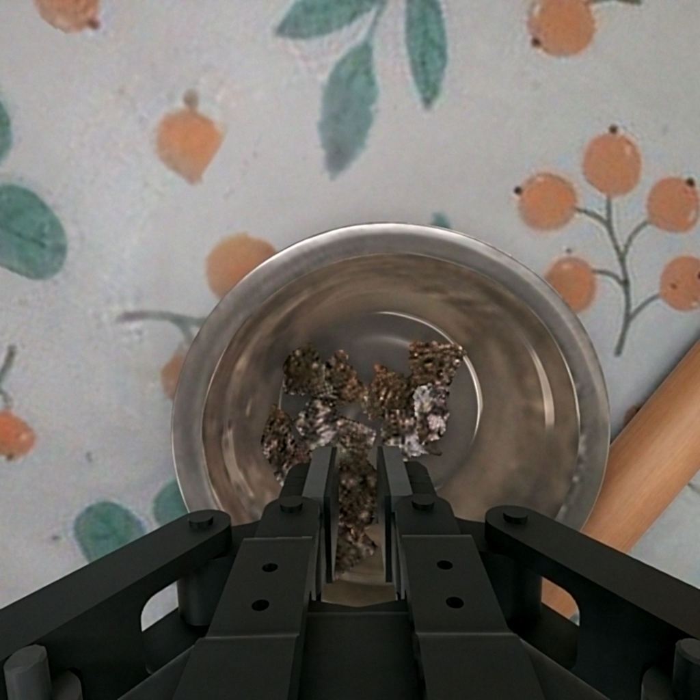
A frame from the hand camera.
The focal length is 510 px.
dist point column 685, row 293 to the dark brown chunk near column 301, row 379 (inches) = 5.9
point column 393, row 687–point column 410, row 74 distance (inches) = 7.1
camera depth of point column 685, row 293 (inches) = 7.6
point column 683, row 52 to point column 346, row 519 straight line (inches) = 7.8
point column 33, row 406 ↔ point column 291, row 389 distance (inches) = 4.1
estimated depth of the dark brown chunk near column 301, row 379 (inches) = 7.4
